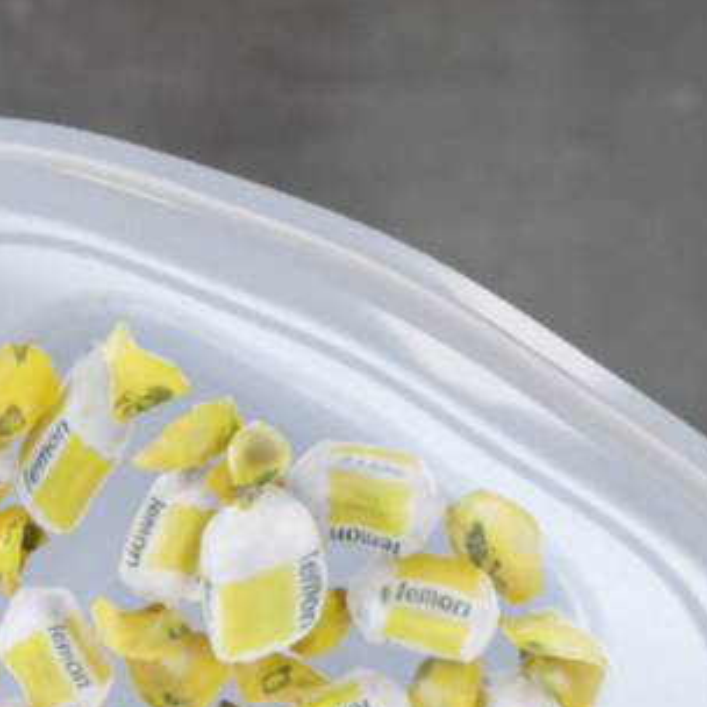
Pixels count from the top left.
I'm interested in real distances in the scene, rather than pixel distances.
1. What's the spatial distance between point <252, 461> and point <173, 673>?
4.2 cm.
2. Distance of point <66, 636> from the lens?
14.4 cm.
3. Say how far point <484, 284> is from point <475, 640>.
6.3 cm.
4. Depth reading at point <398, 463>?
15.2 cm.
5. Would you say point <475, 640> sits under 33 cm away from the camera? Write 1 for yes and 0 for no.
1
